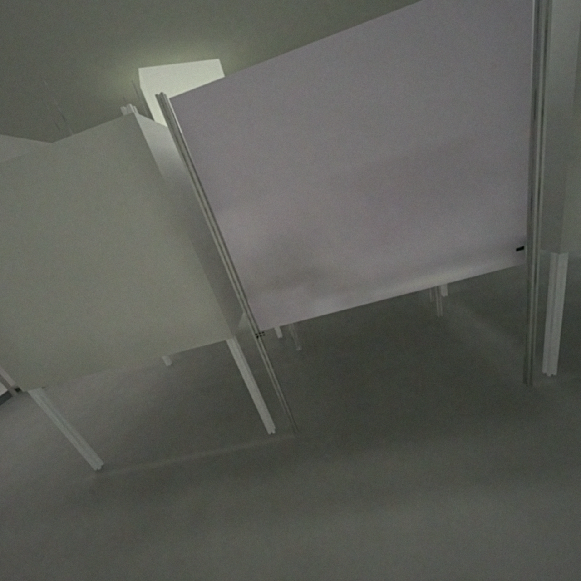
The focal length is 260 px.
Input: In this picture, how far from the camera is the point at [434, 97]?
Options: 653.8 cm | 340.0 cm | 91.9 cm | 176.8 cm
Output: 91.9 cm
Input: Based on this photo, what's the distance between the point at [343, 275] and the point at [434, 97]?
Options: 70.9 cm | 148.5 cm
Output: 70.9 cm
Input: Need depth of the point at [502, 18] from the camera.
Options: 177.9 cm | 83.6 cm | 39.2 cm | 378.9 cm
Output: 83.6 cm
